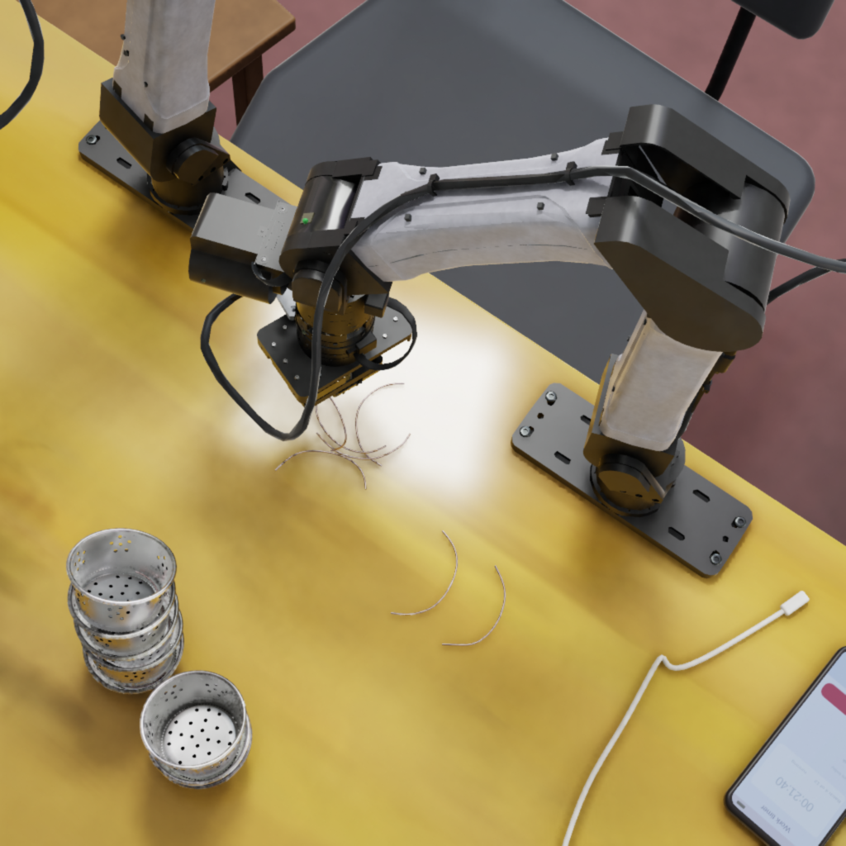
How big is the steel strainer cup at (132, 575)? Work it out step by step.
Actual size ≈ 7.2 cm
Endpoints: (74, 593), (175, 562)
Size in the image = √((175 − 74)² + (593 − 562)²) = 106 px
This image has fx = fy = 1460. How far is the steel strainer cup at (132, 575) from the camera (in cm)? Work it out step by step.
Depth = focal length × actual size / size in the image = 1460 × 7.2 / 106 = 99.2 cm
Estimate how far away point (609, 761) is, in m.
1.121
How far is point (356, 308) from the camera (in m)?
1.005
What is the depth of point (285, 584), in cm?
115.6
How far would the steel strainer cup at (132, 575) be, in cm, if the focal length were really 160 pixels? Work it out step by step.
Depth = focal length × actual size / size in the image = 160 × 7.2 / 106 = 10.9 cm
